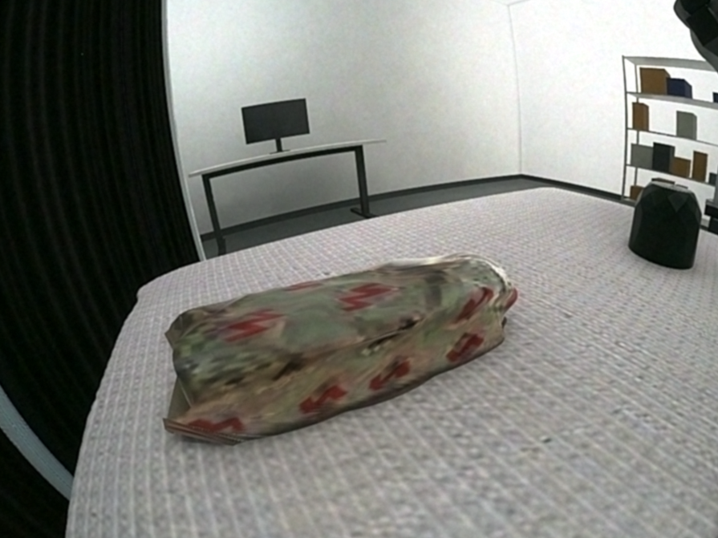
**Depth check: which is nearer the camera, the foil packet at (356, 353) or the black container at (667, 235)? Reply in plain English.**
The foil packet is closest.

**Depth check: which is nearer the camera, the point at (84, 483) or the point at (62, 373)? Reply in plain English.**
The point at (84, 483) is closest.

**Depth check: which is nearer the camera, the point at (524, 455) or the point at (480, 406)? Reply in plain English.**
The point at (524, 455) is closest.

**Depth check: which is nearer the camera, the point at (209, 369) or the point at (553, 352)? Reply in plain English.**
The point at (209, 369) is closest.

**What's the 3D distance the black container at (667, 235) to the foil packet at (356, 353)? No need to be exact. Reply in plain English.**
About 11 inches, straight-line.

